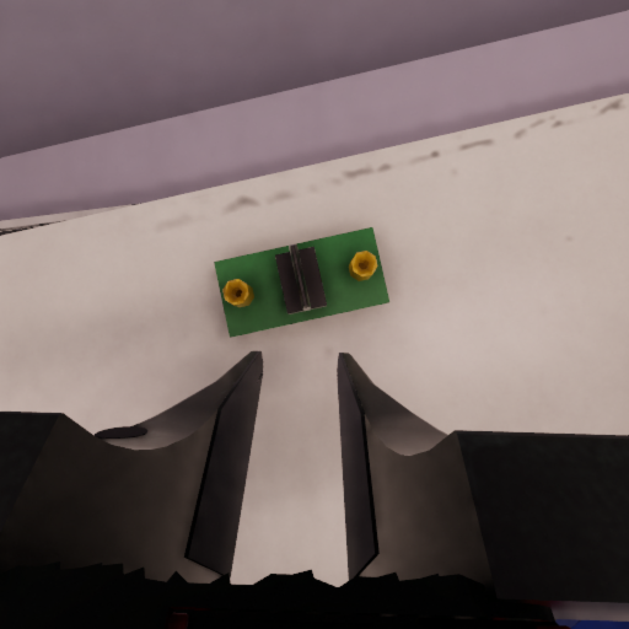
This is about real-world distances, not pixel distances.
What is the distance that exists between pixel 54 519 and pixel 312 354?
0.665ft

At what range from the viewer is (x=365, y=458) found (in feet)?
0.283

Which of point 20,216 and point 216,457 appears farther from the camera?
point 20,216

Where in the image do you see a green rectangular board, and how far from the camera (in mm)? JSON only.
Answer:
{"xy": [354, 259], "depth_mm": 202}

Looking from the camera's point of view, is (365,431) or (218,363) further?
(218,363)

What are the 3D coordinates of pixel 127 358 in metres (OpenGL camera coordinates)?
(-0.107, -0.025, -0.241)

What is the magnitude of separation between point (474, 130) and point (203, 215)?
0.164 meters

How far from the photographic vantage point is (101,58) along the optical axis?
21.9 cm

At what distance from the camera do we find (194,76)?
0.249 m

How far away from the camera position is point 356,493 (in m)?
0.099

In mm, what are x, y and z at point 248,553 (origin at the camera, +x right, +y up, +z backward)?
(-37, -133, -236)

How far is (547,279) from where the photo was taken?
241mm

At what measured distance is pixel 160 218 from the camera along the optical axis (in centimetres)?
24.5

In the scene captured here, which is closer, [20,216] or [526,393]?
[526,393]

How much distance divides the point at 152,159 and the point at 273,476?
0.766 feet

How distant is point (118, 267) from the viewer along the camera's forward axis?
244 millimetres

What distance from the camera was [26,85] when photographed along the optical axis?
0.740ft

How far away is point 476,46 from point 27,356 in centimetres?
34.2
